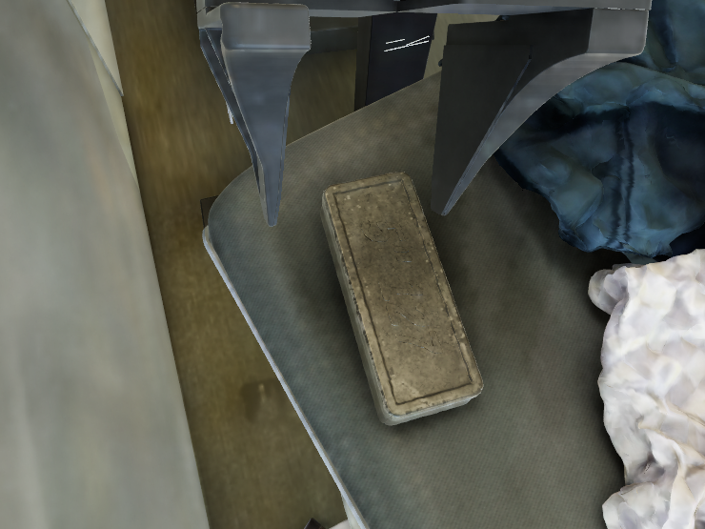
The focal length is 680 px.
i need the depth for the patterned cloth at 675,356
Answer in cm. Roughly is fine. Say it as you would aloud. thirty-four centimetres
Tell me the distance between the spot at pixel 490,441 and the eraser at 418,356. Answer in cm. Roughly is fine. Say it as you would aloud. six centimetres
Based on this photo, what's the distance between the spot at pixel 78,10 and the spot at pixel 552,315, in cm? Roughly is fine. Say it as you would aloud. ninety-four centimetres
